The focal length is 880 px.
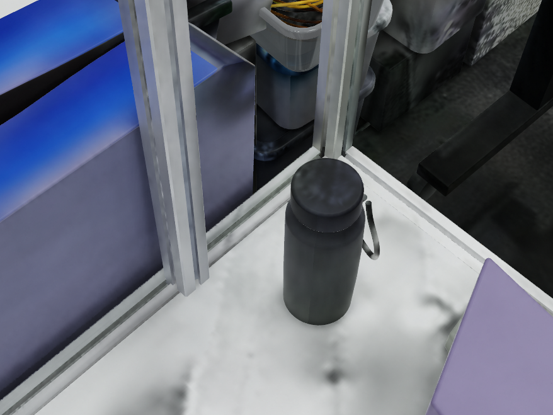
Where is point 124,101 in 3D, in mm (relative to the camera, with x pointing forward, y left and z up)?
(830, 141, 98)

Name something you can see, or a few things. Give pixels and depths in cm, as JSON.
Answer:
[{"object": "lilac box", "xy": [501, 358], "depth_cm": 88.7}, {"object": "dark grey flask", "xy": [332, 259], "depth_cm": 86.3}]

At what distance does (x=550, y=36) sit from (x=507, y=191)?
0.570m

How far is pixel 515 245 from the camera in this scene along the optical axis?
1.941 m

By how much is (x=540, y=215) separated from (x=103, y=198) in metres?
1.365

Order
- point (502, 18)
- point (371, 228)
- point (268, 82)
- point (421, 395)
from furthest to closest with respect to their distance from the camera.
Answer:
point (502, 18), point (268, 82), point (421, 395), point (371, 228)

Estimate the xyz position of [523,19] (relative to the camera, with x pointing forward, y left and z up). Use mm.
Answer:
(2301, -648, 494)

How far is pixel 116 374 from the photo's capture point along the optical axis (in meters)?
0.964

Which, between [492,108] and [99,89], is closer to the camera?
[99,89]

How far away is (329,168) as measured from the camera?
83.2 centimetres

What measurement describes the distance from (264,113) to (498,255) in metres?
0.610

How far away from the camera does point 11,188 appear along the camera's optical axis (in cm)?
76.9

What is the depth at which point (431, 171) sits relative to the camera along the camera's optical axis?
1571 mm

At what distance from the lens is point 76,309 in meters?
0.977

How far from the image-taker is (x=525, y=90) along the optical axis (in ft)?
5.391

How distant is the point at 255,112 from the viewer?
163.0 centimetres

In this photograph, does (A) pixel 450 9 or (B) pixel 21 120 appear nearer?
(B) pixel 21 120

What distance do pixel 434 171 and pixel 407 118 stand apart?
1.930ft
